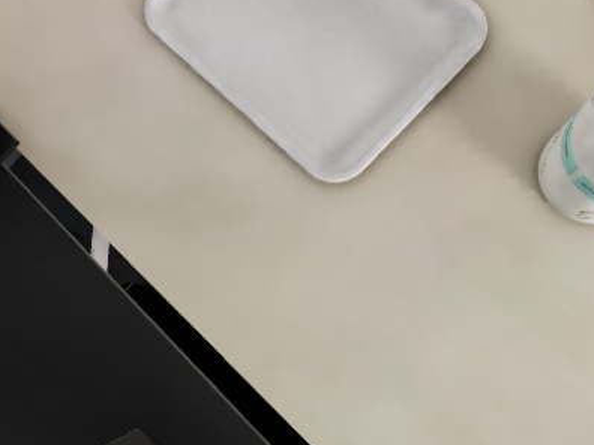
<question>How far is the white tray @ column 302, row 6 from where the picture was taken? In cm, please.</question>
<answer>~54.7 cm.</answer>
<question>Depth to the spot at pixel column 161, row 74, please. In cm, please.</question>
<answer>~55.5 cm.</answer>
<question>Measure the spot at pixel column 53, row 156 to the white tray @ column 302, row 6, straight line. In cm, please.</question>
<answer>~26.9 cm.</answer>
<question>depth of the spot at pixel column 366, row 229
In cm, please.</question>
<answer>~51.5 cm.</answer>
